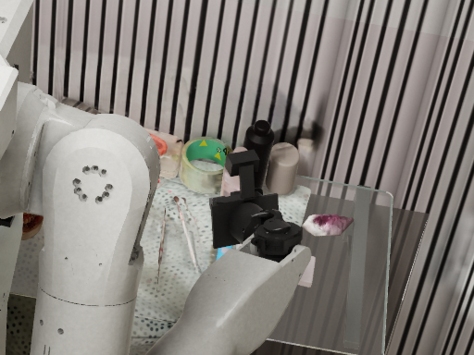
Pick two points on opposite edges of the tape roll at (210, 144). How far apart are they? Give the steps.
Physical size: about 10.0 cm
Opposite edges: (195, 191), (211, 136)
Apparent size = sqrt((211 - 195)^2 + (191 - 136)^2) = 57 px
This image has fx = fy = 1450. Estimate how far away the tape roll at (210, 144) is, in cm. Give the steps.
Depth = focal length * physical size / apparent size = 1450 * 10.0 / 57 = 254.4 cm
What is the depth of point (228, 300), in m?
1.879
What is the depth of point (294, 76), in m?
2.357
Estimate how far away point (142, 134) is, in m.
1.635
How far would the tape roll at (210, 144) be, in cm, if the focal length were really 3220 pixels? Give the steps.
Depth = focal length * physical size / apparent size = 3220 * 10.0 / 57 = 564.9 cm
